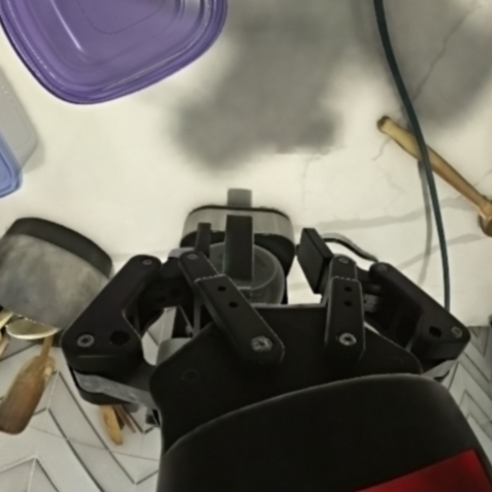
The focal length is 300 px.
In image space from the wrist cam, does the gripper go up or down toward the purple lid at 140,3?
up
wrist view, fingers at point 219,103, up or down?
up
Relative to where the hand is now, is the purple lid at 140,3 left or right?
left
How far must I translate sideways so my jaws align with point 219,103?
left 0.8in
Depth reading at the purple lid at 140,3?
6.6in
